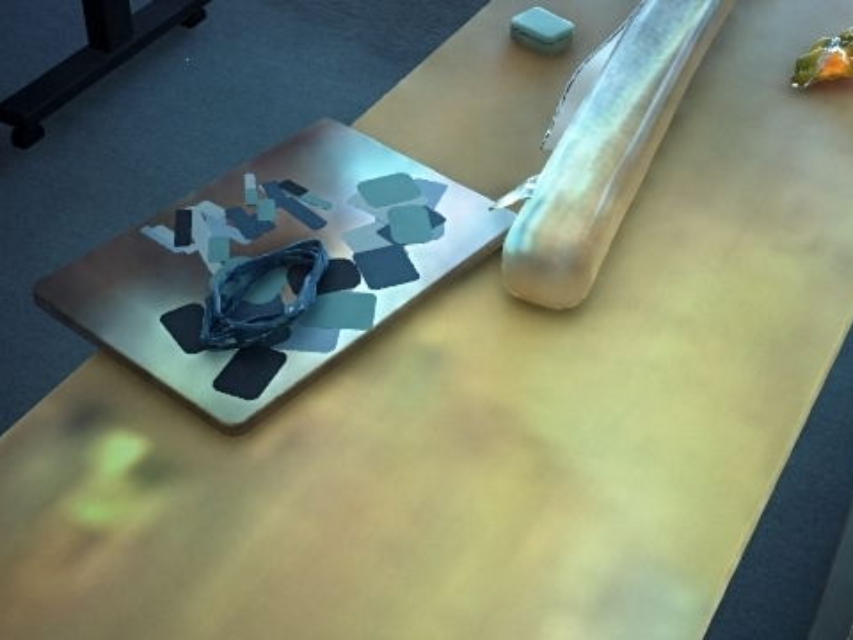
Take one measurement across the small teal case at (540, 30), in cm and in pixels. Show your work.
Actual span ≈ 6.1 cm
Edge pixels: (512, 17), (570, 44)
Apparent span = √((570 - 512)² + (44 - 17)²) = 64 px
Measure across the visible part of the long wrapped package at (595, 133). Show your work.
Actual span ≈ 9.1 cm
Edge pixels: (556, 113), (650, 161)
Apparent span = √((650 - 556)² + (161 - 113)²) = 106 px
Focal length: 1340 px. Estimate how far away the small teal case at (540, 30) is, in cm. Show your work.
Depth = focal length × actual span / apparent span = 1340 × 6.1 / 64 = 127.7 cm
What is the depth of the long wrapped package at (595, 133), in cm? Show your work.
Depth = focal length × actual span / apparent span = 1340 × 9.1 / 106 = 115.0 cm
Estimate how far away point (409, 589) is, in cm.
80.9
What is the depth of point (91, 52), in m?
2.53
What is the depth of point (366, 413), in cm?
91.8
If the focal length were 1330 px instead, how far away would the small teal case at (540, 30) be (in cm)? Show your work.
Depth = focal length × actual span / apparent span = 1330 × 6.1 / 64 = 126.8 cm
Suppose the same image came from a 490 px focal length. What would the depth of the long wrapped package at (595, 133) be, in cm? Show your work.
Depth = focal length × actual span / apparent span = 490 × 9.1 / 106 = 42.1 cm
